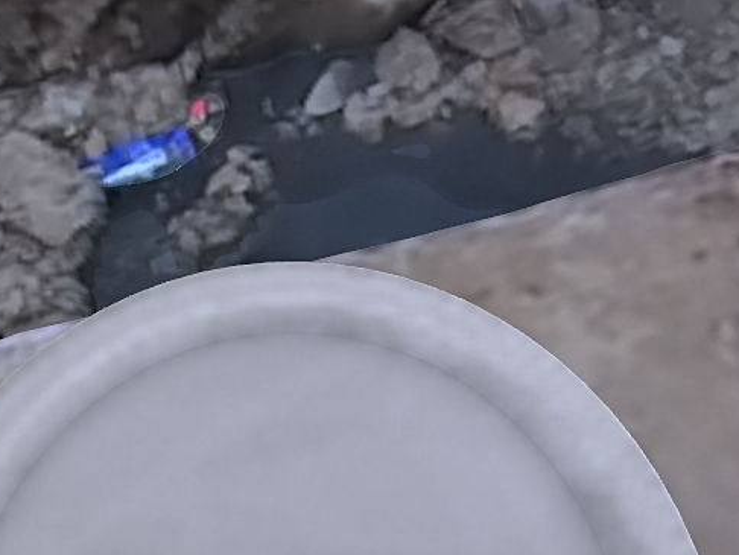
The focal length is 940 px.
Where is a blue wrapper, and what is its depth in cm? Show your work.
Position in the image: (192, 143)
Opposite edges: (112, 185), (224, 109)
Apparent span = sqrt((224 - 112)^2 + (185 - 109)^2) = 135 px
True span: about 10.1 cm
Depth = focal length * true span / apparent span = 940 * 10.1 / 135 = 70.3 cm
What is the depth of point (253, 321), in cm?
10.9
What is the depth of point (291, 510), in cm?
9.8
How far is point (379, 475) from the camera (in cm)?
10.0
